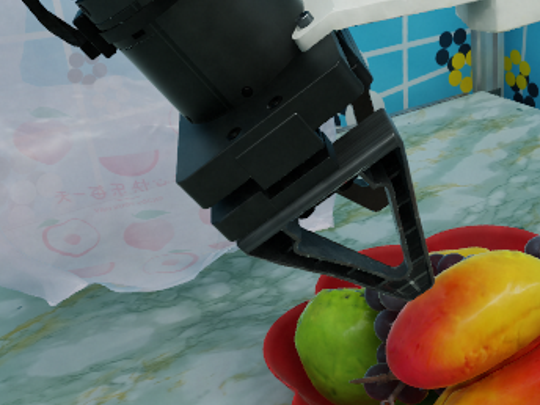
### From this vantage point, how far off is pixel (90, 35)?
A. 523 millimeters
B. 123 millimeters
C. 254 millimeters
C

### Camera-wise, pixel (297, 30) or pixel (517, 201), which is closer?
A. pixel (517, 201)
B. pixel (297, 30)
B

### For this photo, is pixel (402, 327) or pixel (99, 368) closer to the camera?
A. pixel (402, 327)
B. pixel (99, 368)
A

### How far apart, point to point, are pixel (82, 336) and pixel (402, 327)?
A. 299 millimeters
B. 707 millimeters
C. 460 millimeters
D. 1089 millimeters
A

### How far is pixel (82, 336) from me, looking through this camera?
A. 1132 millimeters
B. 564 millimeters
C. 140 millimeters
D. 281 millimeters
B

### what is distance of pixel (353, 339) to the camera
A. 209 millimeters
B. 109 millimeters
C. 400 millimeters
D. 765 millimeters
C

